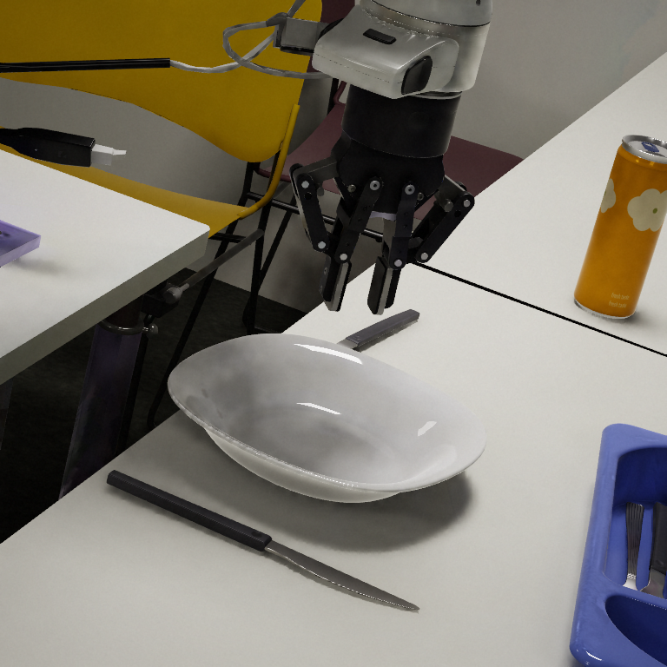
**What's the depth of the knife near x=258, y=540 in this frame in m?**
about 1.22 metres

**In this picture, how far from the camera is the ribbed fork near x=634, y=522 in m?**
about 1.37 metres

**I'd like the distance from the camera to the white plate near x=303, y=398. [m]**
about 1.42 metres

**Could you tell me how far apart the ribbed fork near x=634, y=522 and the knife near x=258, y=540 really are in m?**
about 0.30 metres

